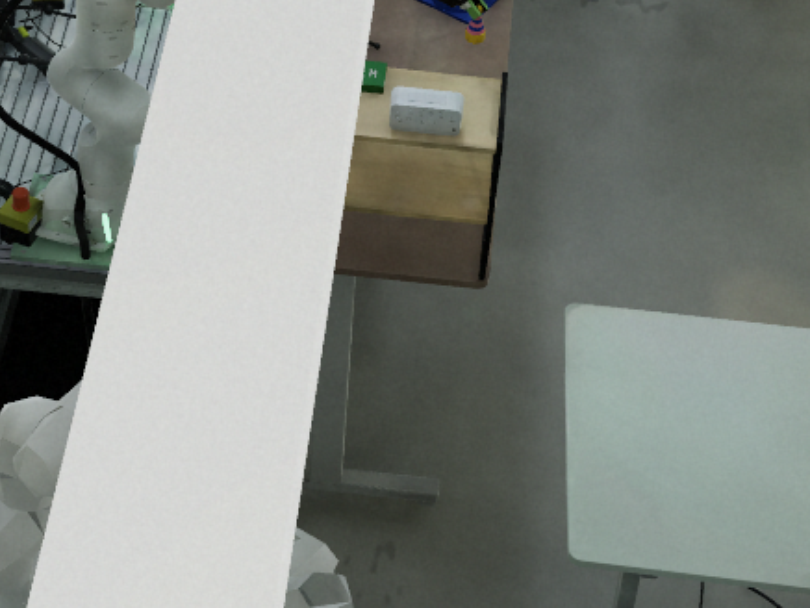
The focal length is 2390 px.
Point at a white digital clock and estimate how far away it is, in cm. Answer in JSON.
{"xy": [417, 117], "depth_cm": 433.5}
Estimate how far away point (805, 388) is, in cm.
446.1
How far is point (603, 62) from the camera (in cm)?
640.8
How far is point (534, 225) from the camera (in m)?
5.941
